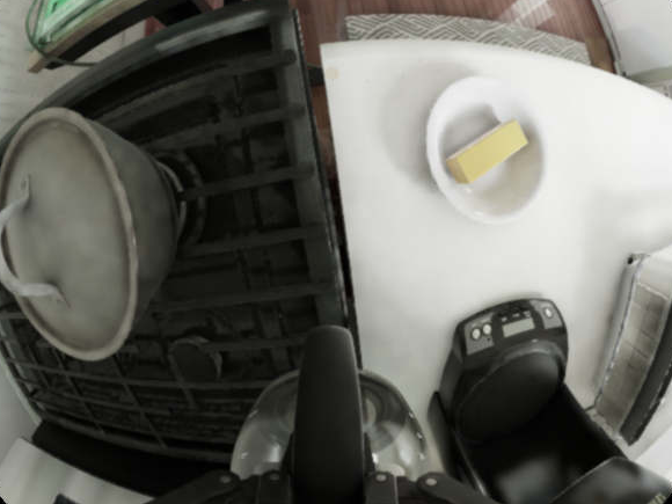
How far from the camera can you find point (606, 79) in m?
0.222

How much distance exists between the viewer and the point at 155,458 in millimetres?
327

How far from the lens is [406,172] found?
258 millimetres

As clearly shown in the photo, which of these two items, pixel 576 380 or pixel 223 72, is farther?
pixel 576 380

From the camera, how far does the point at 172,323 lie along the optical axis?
0.324m

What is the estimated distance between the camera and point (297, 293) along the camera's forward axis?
0.251 metres

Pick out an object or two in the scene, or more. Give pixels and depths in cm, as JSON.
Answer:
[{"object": "stove grate", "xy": [89, 431], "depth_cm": 32.1}, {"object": "yellow block", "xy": [497, 144], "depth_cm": 21.9}, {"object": "pot lid", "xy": [48, 239], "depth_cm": 12.4}]

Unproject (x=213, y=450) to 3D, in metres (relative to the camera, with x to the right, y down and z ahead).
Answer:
(-0.176, 0.288, 0.323)

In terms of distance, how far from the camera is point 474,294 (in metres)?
0.291

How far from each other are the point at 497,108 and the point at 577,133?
138 millimetres

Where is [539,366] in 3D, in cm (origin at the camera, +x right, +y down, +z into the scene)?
(24.4, 13.9, 26.8)

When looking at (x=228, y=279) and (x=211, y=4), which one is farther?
(x=211, y=4)

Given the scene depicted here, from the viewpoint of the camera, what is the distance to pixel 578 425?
8.52 inches

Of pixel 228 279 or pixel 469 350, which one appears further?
pixel 228 279

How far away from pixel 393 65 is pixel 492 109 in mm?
108

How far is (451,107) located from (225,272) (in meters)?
0.293

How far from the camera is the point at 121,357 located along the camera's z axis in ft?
1.087

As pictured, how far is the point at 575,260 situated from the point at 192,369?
1.663 ft
